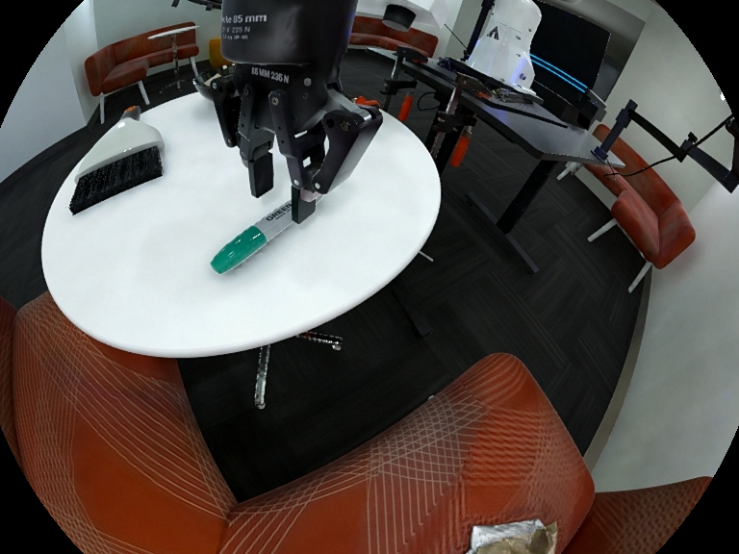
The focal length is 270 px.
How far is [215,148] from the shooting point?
301 millimetres

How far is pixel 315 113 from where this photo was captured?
13.3 cm

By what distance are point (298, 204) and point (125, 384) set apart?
0.468 m

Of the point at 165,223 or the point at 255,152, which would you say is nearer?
the point at 255,152

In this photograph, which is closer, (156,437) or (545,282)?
(156,437)

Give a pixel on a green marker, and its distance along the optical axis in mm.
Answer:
(274,220), 223 mm

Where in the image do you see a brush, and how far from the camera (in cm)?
(123, 159), 23.6 cm

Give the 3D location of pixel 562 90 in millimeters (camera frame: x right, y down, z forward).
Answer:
(657, -635, 617)

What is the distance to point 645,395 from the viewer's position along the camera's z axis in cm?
73.9

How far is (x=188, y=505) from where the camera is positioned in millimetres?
248

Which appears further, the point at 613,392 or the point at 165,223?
the point at 613,392

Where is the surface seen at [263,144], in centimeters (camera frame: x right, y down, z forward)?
(-8.3, -10.3, 18.6)

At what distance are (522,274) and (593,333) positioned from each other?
606mm

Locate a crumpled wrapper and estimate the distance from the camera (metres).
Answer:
[480, 533], 0.296 metres

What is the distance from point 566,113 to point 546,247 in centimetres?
107.0

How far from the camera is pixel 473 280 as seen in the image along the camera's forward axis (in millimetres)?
1237

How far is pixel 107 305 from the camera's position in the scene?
156 mm

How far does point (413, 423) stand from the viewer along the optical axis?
0.425m

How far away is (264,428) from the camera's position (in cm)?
72.8

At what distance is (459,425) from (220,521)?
435mm
